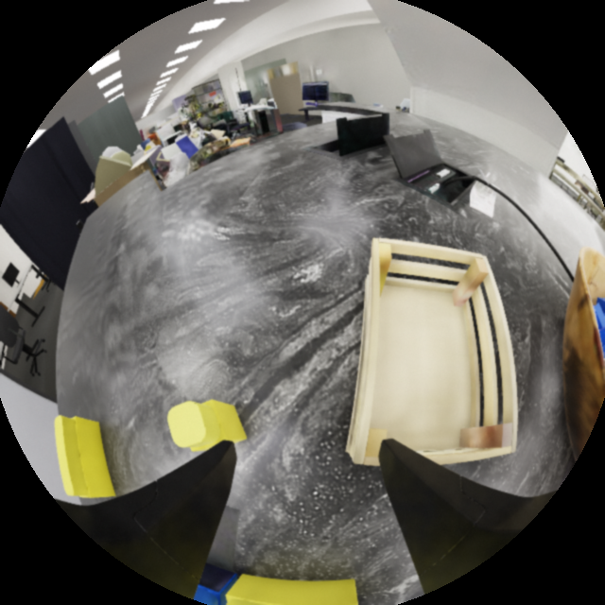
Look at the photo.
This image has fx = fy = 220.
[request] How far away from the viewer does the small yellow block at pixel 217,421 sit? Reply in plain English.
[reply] Estimated at 4.9 in.
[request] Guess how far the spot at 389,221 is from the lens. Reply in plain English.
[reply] Maybe 10.4 in.
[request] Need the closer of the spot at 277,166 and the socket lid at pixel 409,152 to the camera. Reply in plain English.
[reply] The socket lid at pixel 409,152 is the nearer one.
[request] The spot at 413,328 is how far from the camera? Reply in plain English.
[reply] 7.0 in or so.
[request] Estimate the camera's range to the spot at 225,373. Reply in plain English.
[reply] Somewhere near 7.2 in.
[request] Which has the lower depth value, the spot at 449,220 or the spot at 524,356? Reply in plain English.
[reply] The spot at 524,356 is closer to the camera.
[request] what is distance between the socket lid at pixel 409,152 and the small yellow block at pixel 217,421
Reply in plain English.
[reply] Straight line: 19.6 in.
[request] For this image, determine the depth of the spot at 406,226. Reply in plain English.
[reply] I'd say 10.1 in.
